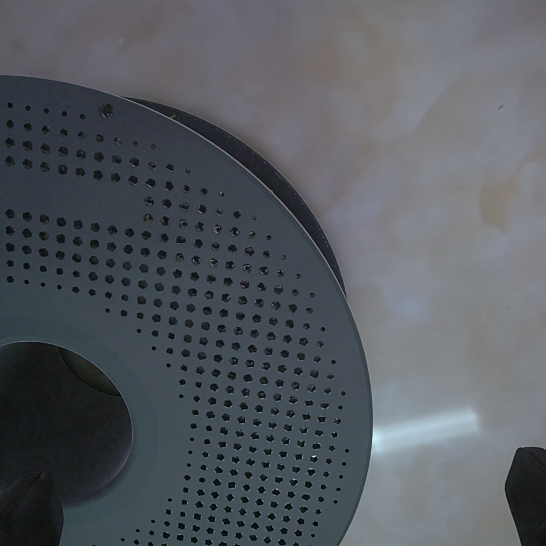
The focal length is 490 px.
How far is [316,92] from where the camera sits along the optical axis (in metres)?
0.180

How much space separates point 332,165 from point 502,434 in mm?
140

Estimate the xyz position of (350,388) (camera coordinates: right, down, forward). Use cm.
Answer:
(2.2, 3.3, 13.8)

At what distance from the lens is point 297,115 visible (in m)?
0.182

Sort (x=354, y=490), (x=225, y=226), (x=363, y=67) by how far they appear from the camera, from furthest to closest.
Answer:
(x=363, y=67) > (x=354, y=490) > (x=225, y=226)

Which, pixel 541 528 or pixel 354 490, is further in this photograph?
pixel 354 490

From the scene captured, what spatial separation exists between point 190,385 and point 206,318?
2.1 cm

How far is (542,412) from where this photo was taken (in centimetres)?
21.1

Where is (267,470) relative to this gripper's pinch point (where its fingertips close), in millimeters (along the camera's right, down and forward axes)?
(-3, 17, 49)

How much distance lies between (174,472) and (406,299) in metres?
0.111

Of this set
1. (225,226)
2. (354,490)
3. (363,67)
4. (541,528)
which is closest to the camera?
(541,528)

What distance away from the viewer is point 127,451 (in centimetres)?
16.6

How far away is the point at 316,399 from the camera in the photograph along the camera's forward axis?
0.457 ft

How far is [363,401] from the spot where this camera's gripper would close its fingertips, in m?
0.048

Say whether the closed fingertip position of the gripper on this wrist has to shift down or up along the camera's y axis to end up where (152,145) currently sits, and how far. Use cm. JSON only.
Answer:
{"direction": "up", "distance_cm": 7.5}

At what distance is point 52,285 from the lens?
0.134 m

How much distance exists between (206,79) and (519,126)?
0.383ft

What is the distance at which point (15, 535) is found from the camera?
0.274ft

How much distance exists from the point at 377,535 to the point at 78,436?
147 mm

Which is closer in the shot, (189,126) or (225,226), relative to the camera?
(225,226)

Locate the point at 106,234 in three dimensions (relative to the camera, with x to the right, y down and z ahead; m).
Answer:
(-0.044, -0.010, 0.129)

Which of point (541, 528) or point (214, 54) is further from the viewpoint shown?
point (214, 54)

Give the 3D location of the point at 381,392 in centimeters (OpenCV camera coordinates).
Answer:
(4.7, 5.2, 21.2)

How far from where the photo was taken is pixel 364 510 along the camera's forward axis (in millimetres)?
230

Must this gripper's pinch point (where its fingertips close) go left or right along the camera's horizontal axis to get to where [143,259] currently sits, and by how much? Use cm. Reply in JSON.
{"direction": "left", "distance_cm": 3.7}

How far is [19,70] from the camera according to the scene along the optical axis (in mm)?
183

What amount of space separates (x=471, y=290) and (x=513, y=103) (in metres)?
0.072
